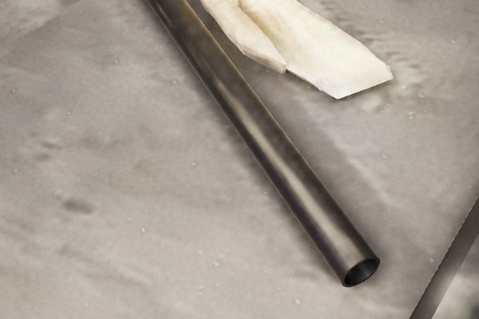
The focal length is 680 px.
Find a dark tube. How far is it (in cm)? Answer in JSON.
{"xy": [316, 208], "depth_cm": 33.1}
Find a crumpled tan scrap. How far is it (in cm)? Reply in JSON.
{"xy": [288, 22], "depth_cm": 42.5}
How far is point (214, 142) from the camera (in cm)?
39.2
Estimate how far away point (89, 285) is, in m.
0.348
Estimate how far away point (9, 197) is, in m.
0.388
